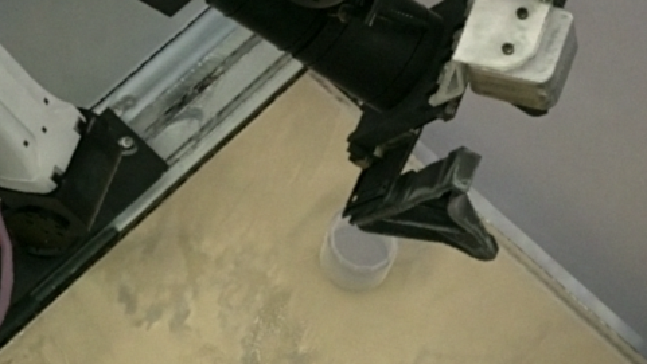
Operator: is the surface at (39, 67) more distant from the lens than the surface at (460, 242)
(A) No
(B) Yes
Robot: B
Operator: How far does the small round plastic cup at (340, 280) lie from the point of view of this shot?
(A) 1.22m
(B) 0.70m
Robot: A
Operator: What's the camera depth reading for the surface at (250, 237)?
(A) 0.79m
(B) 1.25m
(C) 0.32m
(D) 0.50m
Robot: B
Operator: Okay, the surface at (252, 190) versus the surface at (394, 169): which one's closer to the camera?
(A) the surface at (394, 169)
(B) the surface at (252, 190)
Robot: A
